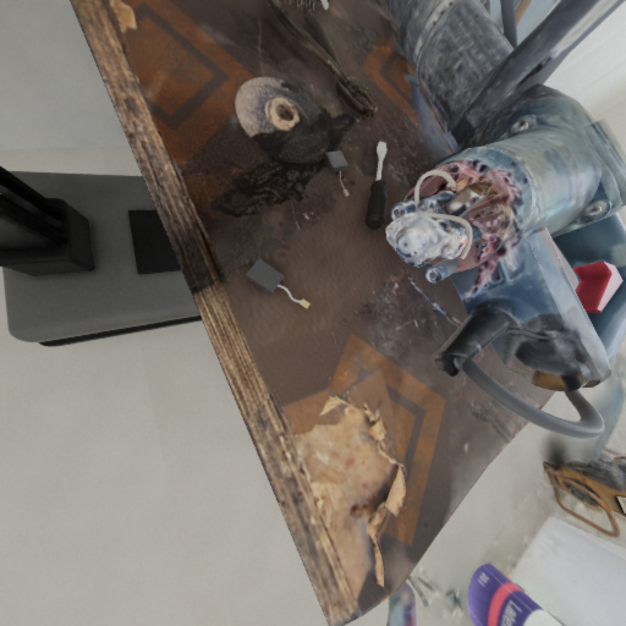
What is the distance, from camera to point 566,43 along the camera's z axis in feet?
0.467

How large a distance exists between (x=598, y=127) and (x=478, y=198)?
130 millimetres

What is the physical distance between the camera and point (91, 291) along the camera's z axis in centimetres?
51.9

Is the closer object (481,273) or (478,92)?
(481,273)

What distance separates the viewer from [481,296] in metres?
0.149

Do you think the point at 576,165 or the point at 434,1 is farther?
the point at 434,1

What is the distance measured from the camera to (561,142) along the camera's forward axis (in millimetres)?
127

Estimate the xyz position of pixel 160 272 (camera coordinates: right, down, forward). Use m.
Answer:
(-0.452, -0.122, 0.573)

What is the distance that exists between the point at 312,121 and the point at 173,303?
59.2 centimetres

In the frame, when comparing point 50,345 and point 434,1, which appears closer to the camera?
point 434,1

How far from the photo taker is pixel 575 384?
5.29 inches

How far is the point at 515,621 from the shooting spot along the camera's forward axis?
0.800 metres

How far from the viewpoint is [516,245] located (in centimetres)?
12.0

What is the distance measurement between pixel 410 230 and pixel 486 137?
0.153 m

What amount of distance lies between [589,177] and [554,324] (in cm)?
10.5

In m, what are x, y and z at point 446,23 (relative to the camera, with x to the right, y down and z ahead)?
(0.128, -0.277, 0.185)

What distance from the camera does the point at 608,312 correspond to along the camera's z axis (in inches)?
6.24
